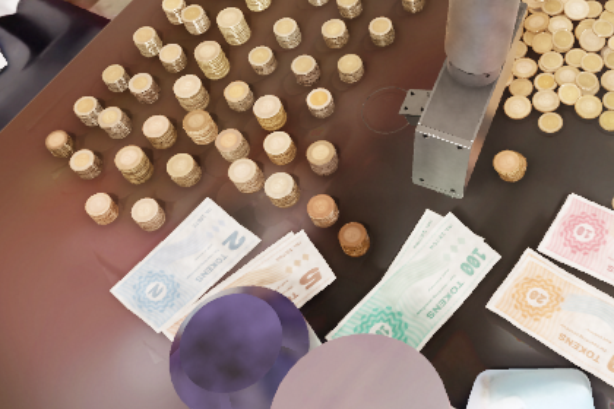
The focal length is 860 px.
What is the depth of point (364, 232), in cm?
79.1
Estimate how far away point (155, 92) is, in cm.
91.1
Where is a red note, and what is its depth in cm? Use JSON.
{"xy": [605, 241], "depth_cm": 77.9}
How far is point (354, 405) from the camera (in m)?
0.541
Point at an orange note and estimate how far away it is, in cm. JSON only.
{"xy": [531, 300], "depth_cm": 76.1}
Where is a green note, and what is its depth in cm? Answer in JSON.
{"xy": [410, 291], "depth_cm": 77.9}
